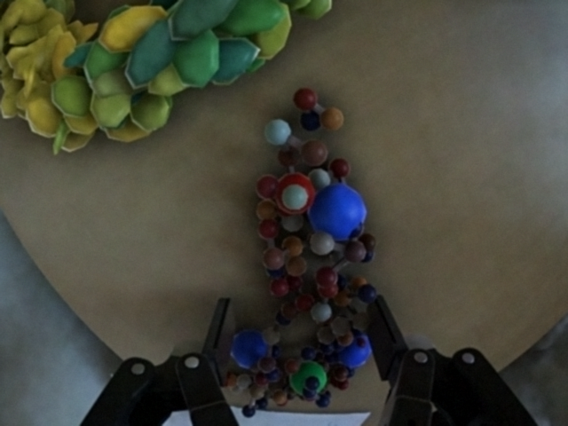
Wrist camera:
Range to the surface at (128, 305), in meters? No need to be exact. 0.14m
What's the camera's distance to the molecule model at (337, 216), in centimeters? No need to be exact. 9cm
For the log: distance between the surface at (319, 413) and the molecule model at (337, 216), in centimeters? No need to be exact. 18cm
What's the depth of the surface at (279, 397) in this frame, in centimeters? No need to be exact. 13cm
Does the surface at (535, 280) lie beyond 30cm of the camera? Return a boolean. false
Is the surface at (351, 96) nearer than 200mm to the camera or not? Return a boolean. true
